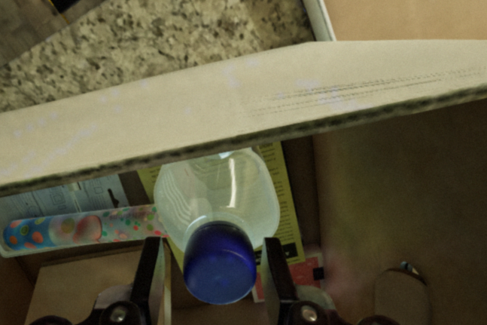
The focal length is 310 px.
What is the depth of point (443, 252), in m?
0.12
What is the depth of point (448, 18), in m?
0.27
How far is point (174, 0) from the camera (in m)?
0.27
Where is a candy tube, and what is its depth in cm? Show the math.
Location: (31, 232)
Endpoints: (83, 212), (86, 244)
Size in pixels = √((86 − 83)² + (244 − 212)²) = 32 px
Actual size ≈ 3.2 cm
Distance = focal length × actual size ÷ size in pixels = 310 × 3.2 ÷ 32 = 31.0 cm
